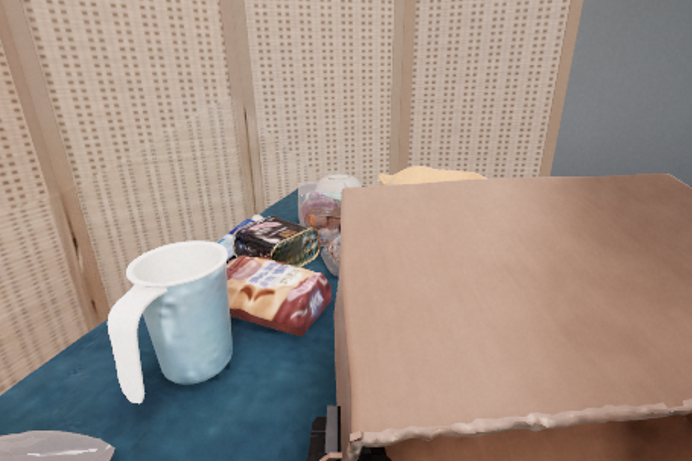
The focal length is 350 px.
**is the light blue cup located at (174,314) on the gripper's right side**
No.

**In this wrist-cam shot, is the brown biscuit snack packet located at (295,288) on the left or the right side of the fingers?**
left

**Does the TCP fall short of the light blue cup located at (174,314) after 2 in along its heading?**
Yes.

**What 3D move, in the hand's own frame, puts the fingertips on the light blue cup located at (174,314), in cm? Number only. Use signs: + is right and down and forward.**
-12.9, -2.6, 10.6

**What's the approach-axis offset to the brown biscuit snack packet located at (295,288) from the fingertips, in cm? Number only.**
20.0

